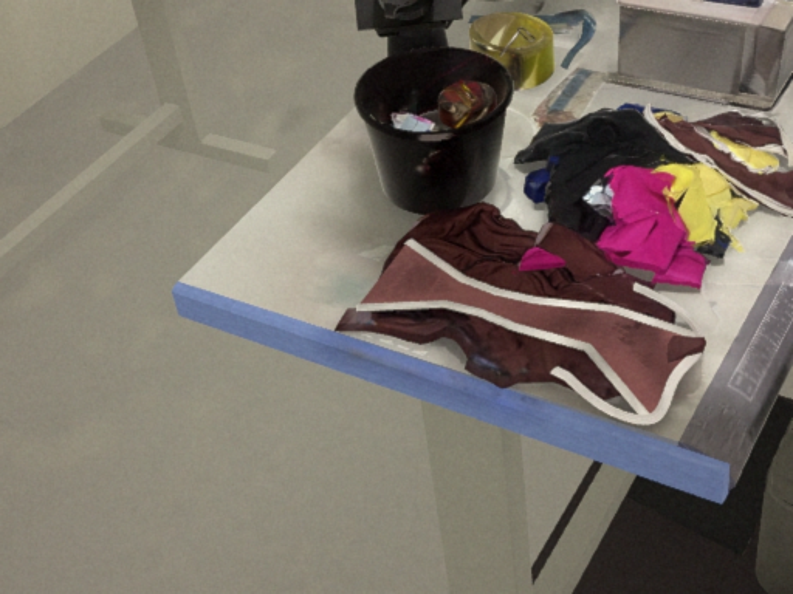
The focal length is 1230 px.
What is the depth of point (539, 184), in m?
1.189
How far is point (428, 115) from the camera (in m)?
1.250
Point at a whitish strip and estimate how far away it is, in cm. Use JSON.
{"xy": [576, 87], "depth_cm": 136.8}
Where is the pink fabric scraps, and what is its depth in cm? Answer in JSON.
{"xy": [637, 238], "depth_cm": 110.2}
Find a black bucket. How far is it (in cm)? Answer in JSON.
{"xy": [420, 172], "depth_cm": 117.7}
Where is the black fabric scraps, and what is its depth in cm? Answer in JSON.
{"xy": [583, 167], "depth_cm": 117.2}
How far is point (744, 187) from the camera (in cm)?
116.7
